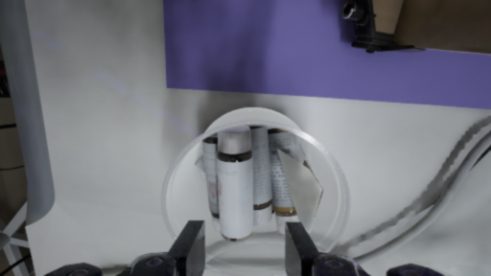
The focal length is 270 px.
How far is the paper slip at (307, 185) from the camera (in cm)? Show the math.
Actual span ≈ 2.2 cm
Edges: (289, 191), (319, 182)
Apparent span = √((319 - 289)² + (191 - 182)²) = 31 px
Distance from the camera = focal length · actual span / apparent span = 270 · 2.2 / 31 = 19.2 cm
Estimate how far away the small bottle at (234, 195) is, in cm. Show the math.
Actual span ≈ 2.3 cm
Edges: (218, 195), (252, 195)
Apparent span = 252 - 218 = 34 px
Distance from the camera = focal length · actual span / apparent span = 270 · 2.3 / 34 = 18.3 cm
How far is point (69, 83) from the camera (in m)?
0.22
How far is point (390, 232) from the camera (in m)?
0.26
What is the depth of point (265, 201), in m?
0.20
